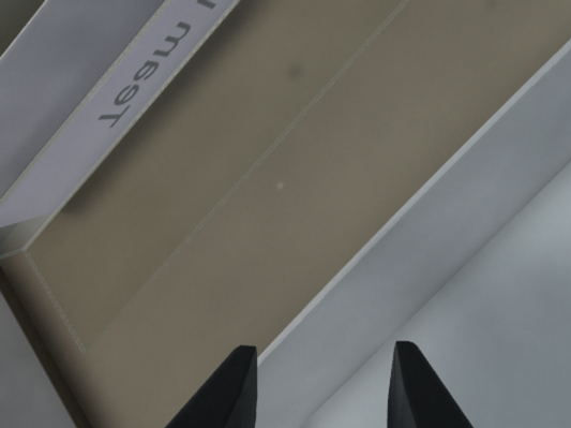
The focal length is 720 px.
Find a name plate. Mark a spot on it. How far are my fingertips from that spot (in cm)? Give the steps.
Where the fingertips would meet: pixel (324, 371), depth ≈ 11.6 cm
Name plate: pixel (168, 144), depth ≈ 26.1 cm
Forward = object depth - fingertip depth = 26.1 - 11.6 = 14.5 cm
Right of the fingertips ≈ -6.0 cm
Down from the fingertips ≈ -5.1 cm
Total distance = sqrt(forward^2 + right^2 + down^2) = sqrt(14.5^2 + (-6.0)^2 + (-5.1)^2) = 16.5 cm
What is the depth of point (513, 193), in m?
0.193
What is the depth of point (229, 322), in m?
0.240
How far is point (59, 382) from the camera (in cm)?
26.2
